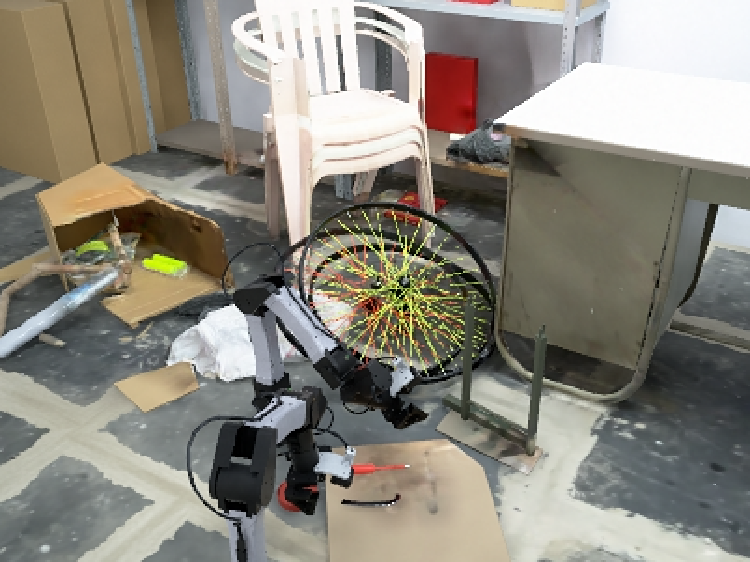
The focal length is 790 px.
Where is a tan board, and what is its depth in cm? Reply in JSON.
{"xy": [435, 516], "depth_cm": 172.6}
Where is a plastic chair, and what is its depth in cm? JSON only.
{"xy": [290, 122], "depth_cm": 239.4}
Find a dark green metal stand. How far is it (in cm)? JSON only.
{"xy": [478, 430], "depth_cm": 199.8}
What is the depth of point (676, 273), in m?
2.00
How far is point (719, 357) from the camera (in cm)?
227.3
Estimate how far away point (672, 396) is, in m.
2.12
